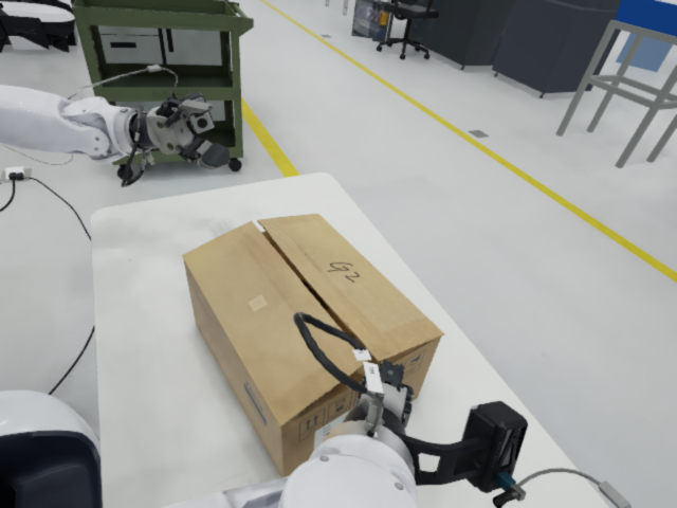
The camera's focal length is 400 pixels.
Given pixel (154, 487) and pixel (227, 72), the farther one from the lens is pixel (227, 72).
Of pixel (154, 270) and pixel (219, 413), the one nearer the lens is pixel (219, 413).
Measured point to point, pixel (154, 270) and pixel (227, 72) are 1830mm apart.
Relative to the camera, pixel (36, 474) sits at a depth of 831mm.
